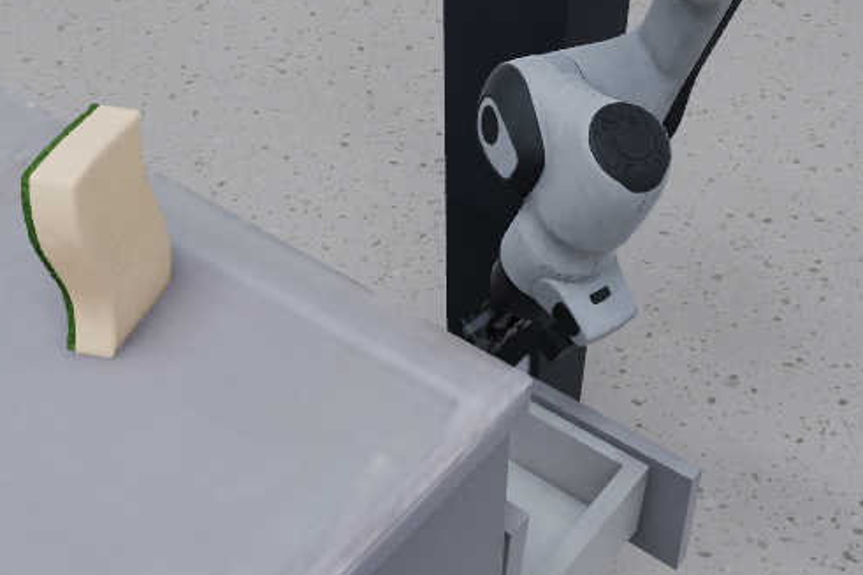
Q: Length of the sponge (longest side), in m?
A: 0.115
